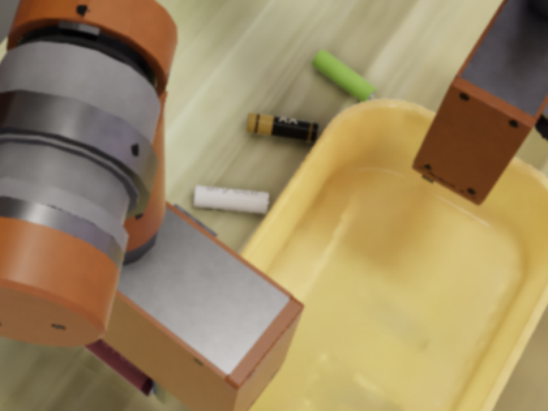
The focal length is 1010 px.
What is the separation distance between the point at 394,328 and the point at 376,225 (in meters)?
0.073

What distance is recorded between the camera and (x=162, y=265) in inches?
15.55

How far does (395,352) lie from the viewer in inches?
25.58

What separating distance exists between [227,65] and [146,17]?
46.8cm

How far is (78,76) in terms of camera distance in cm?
25.3

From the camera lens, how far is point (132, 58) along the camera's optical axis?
0.271 meters

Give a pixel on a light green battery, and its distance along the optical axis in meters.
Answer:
(358,89), 0.722 meters

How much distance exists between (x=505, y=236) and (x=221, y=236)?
0.633 ft

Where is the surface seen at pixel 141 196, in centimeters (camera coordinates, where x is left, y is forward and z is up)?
(3.5, 26.6, 0.2)

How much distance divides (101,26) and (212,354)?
0.526ft

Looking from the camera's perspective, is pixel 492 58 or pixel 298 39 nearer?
pixel 492 58

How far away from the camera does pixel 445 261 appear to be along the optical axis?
2.231 ft

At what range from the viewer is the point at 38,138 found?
24.4cm

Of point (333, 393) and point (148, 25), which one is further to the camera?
point (333, 393)

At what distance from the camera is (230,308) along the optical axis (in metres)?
0.390

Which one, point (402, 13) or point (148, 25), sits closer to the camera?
point (148, 25)

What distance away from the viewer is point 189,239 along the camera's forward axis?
1.315 feet

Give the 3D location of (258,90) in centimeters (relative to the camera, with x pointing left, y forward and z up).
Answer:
(1.1, 72.8, 8.3)

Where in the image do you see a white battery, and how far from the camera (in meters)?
[260,205], 0.676 meters
